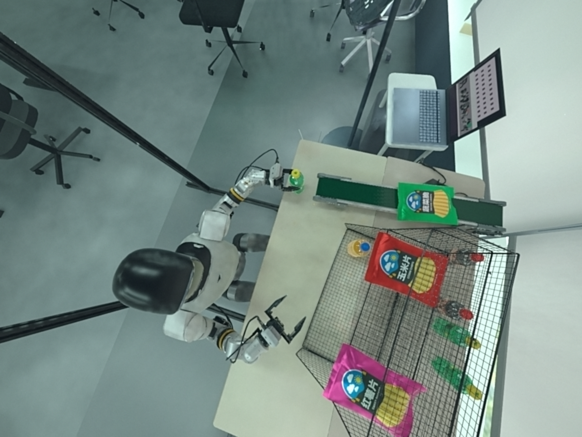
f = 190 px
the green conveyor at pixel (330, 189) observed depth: 30.8 inches
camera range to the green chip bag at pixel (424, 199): 28.4 inches
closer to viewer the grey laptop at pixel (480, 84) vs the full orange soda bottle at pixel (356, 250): the full orange soda bottle
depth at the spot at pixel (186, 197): 68.9 inches
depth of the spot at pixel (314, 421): 27.2 inches
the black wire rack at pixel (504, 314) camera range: 14.5 inches
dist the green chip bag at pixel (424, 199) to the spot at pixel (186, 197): 69.7 inches
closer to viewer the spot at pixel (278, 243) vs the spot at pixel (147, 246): the spot at pixel (278, 243)
